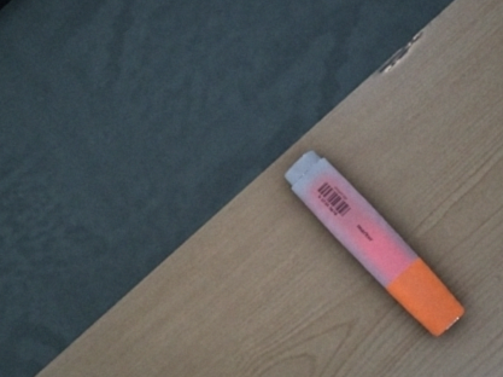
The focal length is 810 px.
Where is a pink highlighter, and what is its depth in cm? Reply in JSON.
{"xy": [326, 183], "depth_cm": 44.8}
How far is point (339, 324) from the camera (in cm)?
45.2
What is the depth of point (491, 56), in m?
0.463
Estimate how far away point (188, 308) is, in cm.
46.5
